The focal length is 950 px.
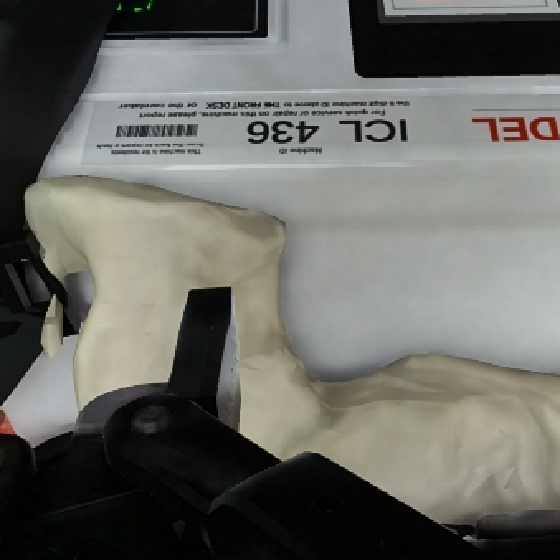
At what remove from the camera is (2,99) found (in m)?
0.366

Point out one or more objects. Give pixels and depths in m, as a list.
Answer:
- black strap [15, 90]: 0.370 m

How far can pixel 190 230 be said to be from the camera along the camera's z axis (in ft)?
1.148

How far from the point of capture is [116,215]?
34.2cm

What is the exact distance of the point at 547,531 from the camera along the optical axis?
9.6 cm

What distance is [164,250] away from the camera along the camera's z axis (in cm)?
35.4

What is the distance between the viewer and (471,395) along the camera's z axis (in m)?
0.402

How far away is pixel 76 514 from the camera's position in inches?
4.23

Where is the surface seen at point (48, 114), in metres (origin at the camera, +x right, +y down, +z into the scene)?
(-0.088, -0.063, 0.361)

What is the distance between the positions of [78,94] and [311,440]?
16.2 cm

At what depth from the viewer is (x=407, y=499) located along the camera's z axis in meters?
0.372

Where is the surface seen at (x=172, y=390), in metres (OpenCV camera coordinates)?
(-0.014, 0.014, 0.122)
